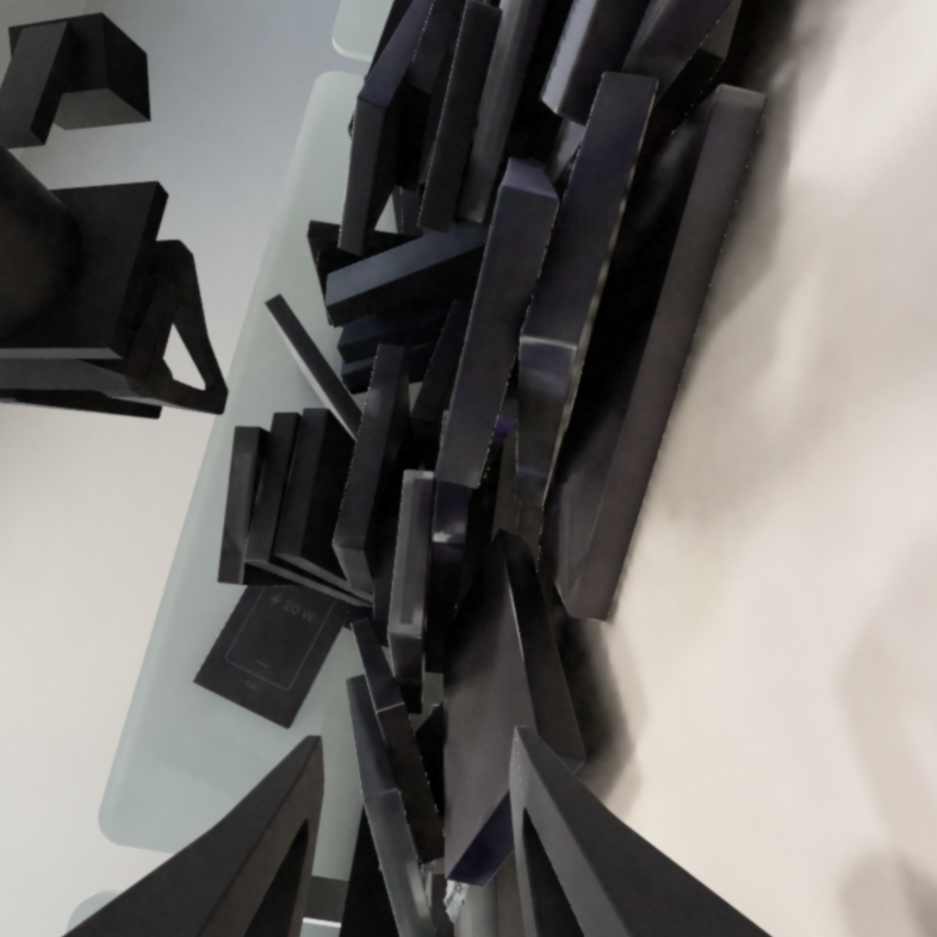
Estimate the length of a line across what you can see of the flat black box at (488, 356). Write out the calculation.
True span ≈ 13.4 cm
Opposite edges: (457, 483), (537, 163)
Span in the image = √((537 − 457)² + (483 − 163)²) = 330 px
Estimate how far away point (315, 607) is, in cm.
50.0
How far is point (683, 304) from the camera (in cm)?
19.2
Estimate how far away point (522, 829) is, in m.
0.098
